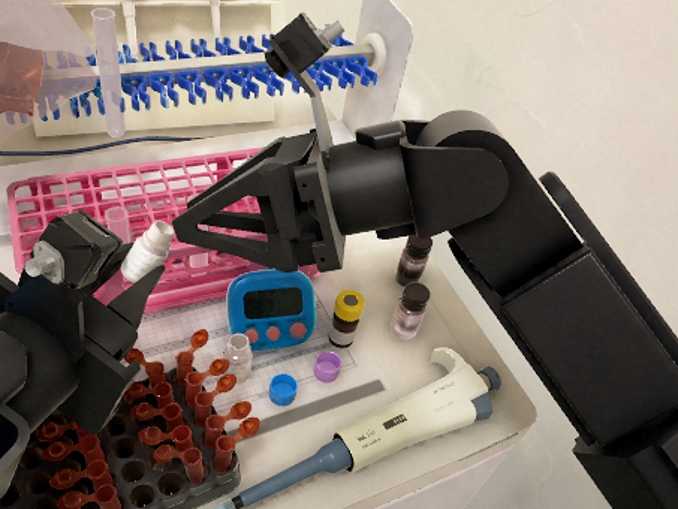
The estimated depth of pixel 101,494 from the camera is 38.2 centimeters.
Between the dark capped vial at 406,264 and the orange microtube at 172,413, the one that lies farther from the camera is the dark capped vial.
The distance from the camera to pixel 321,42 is 35.1 centimeters.
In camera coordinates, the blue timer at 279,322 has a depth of 51.0 centimeters.
